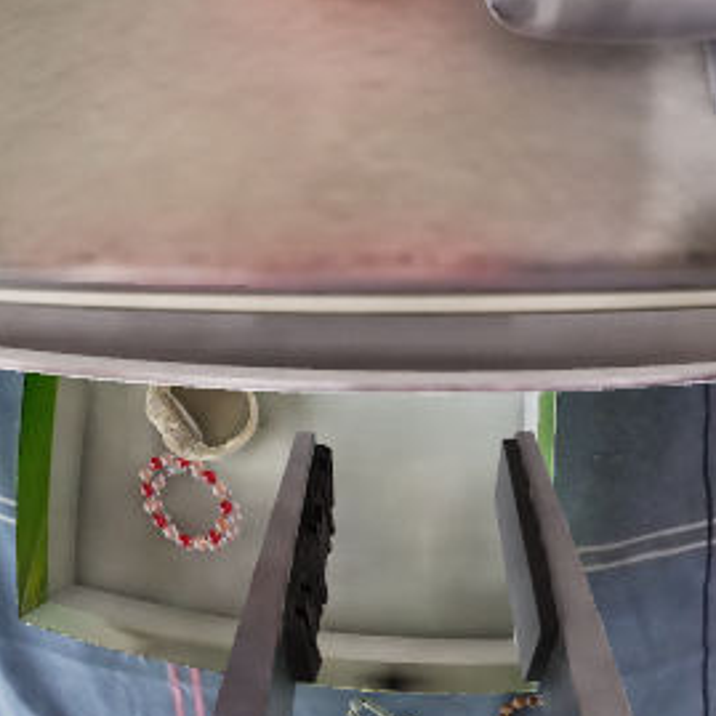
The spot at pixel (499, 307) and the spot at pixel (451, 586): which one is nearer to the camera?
the spot at pixel (499, 307)

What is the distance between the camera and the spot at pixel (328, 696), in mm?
328 mm

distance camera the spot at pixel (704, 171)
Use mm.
104 mm

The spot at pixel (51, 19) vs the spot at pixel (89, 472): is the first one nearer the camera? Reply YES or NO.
YES

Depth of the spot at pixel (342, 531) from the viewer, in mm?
337 mm

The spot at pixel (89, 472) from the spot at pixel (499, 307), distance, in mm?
326 mm

